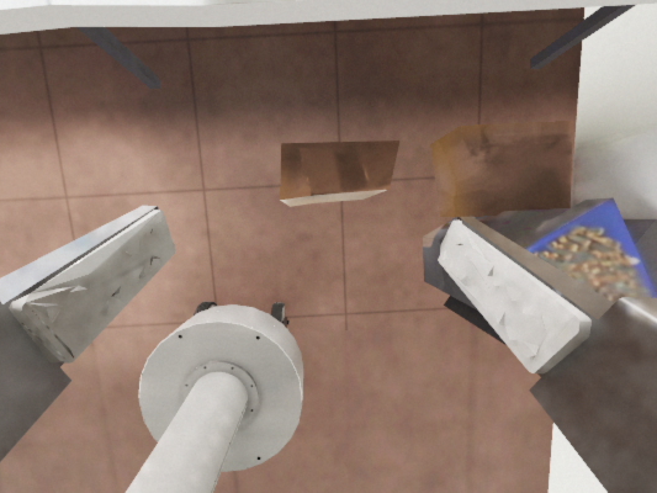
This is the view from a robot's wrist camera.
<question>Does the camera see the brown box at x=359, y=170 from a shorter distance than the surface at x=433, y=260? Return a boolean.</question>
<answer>true</answer>
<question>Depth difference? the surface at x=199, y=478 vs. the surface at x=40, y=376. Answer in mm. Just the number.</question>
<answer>419</answer>
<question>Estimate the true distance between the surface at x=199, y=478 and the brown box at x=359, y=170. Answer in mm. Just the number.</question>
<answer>816</answer>
